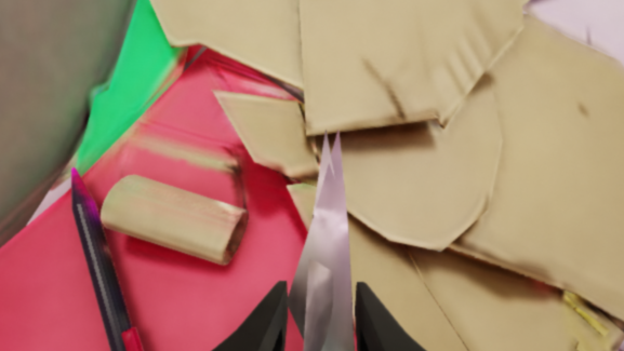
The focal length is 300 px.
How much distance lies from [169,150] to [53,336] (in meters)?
0.121

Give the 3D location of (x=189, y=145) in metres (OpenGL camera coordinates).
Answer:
(-0.085, 0.021, -0.214)

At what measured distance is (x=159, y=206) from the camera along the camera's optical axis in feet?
0.537

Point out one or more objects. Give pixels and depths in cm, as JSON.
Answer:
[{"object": "black writing implement", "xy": [88, 218], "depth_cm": 17.0}, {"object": "small cardboard roll", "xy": [140, 213], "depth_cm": 16.2}]

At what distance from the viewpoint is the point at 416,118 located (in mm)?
216

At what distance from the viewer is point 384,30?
0.239 meters

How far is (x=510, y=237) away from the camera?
209 mm

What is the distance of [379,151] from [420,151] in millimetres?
31

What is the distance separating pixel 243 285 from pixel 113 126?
14.5cm

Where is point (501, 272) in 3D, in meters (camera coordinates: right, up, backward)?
(0.131, -0.068, -0.206)

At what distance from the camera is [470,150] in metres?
0.227

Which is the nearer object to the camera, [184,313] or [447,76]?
[184,313]

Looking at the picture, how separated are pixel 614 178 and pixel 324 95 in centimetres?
23.8

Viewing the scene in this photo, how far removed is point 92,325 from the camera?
17.2 centimetres

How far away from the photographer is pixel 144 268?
7.29 inches

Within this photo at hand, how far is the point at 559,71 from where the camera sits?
10.63 inches

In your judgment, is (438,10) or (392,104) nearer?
(392,104)

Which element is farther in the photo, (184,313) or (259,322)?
(184,313)
